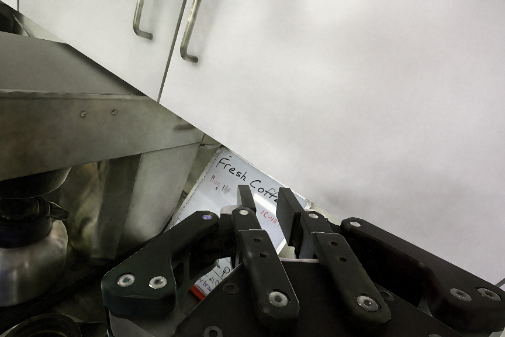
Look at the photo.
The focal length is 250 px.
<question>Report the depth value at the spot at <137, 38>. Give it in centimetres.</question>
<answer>About 34.6 cm.</answer>
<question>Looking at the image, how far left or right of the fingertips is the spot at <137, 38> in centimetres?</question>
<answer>Left by 14.5 cm.</answer>
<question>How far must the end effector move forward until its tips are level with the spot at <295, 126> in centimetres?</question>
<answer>About 10.7 cm.</answer>
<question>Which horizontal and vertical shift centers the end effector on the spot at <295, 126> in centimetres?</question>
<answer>Right by 4.9 cm; up by 3.2 cm.</answer>
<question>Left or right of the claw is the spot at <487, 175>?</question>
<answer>Right.</answer>
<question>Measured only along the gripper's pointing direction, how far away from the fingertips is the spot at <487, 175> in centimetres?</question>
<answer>About 2.6 cm.</answer>
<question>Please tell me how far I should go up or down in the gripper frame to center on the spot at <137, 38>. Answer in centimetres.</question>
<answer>Up by 13.2 cm.</answer>
